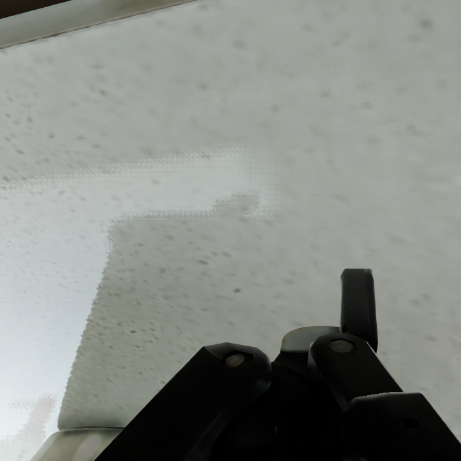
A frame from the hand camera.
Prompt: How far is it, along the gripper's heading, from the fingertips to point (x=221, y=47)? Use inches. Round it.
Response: 4 inches

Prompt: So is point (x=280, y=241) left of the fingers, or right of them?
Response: Left

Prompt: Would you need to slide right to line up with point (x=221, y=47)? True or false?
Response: False

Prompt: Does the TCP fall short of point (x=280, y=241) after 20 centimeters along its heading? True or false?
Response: False

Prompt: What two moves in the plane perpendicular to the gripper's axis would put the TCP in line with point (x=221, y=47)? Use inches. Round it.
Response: 3 inches to the left, then 2 inches up

